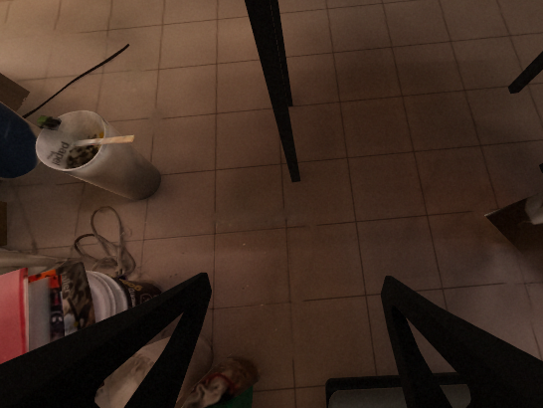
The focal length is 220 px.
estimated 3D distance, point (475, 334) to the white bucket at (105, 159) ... 1044 millimetres
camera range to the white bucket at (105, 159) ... 910 millimetres
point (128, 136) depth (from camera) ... 821 millimetres
